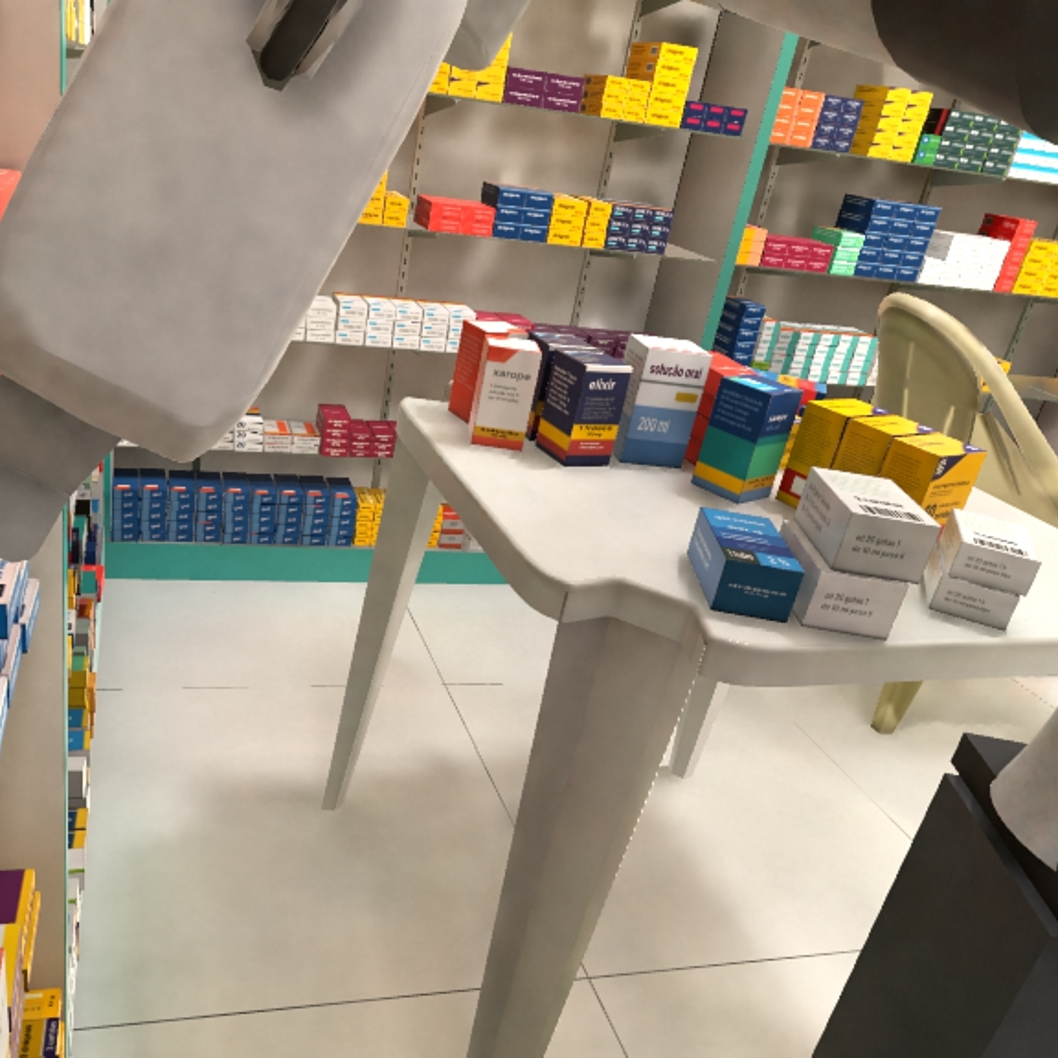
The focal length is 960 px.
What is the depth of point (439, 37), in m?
0.11
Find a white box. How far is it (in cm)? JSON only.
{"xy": [979, 546], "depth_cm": 84.5}
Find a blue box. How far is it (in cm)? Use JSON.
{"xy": [735, 577], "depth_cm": 79.6}
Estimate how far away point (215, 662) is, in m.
1.98
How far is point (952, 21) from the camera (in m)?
0.17
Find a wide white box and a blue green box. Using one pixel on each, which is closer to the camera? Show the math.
Wide white box: pixel (847, 509), depth ≈ 77.6 cm
Blue green box: pixel (765, 423), depth ≈ 102.2 cm
Comparison: 77.6 < 102.2
Closer: wide white box
